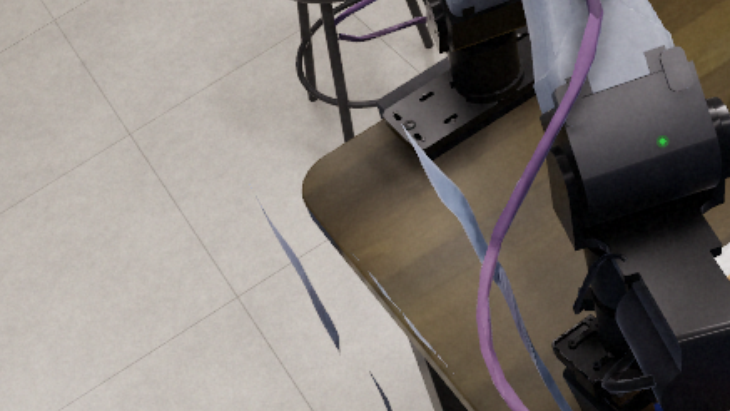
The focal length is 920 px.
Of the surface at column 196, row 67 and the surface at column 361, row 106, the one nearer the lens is the surface at column 361, row 106.
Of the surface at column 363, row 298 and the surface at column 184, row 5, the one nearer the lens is the surface at column 363, row 298.
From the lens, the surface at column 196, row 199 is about 1.96m away.
